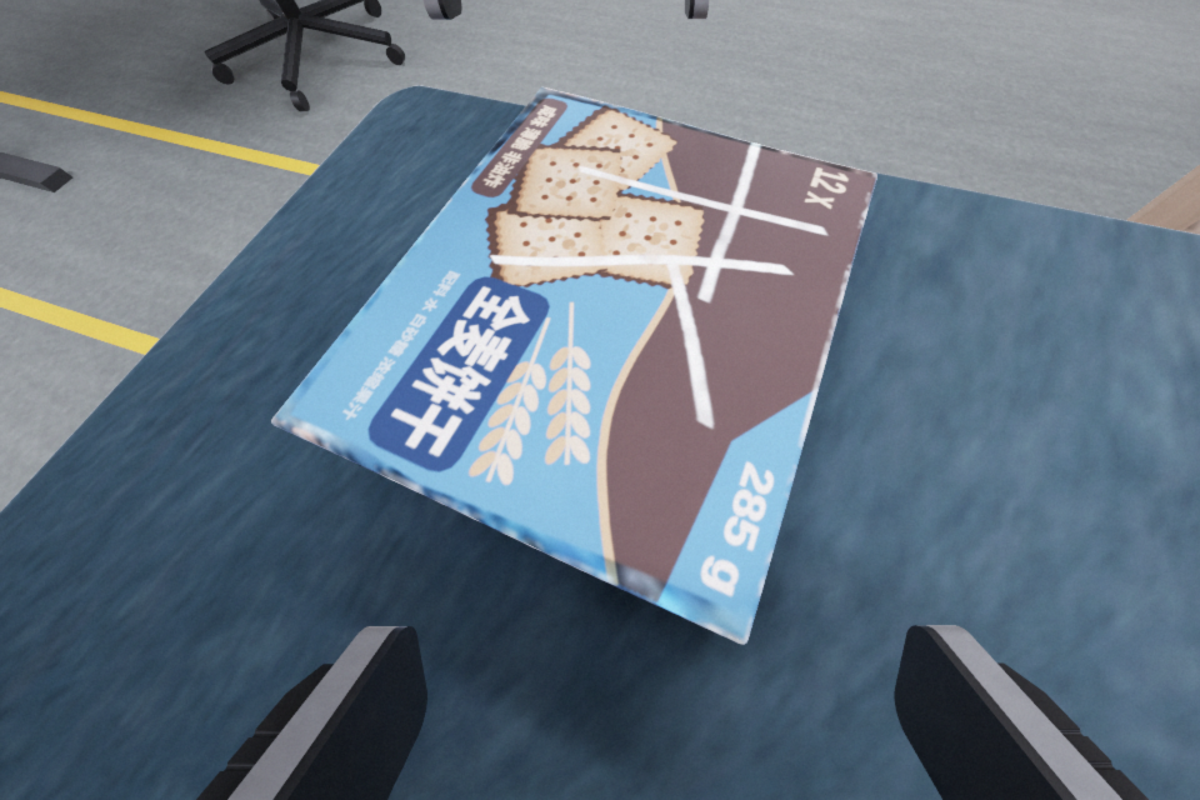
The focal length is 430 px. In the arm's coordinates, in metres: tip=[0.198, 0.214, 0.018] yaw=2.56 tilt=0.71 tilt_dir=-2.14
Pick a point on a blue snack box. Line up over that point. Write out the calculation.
Blue snack box: pixel (526, 376)
Going straight down, the gripper lands at: (655, 619)
Gap right in the image: about -0.037 m
Gap up in the image: about 0.065 m
Image right, in the arm's axes = (cos(yaw), sin(yaw)) = (cos(2.56), sin(2.56)) = (-0.836, 0.549)
Image up, in the arm's axes = (-sin(yaw), cos(yaw)) = (-0.549, -0.836)
Move = gap right * image right + gap up * image up = -0.037 * (-0.836, 0.549) + 0.065 * (-0.549, -0.836) = (-0.005, -0.075) m
New position = tip + move = (0.198, 0.214) + (-0.005, -0.075) = (0.193, 0.139) m
Length of the move = sqrt((-0.005)^2 + (-0.075)^2) = 0.075 m
Lined up to begin with (within 0.02 m)? 0.075 >= 0.02, so no
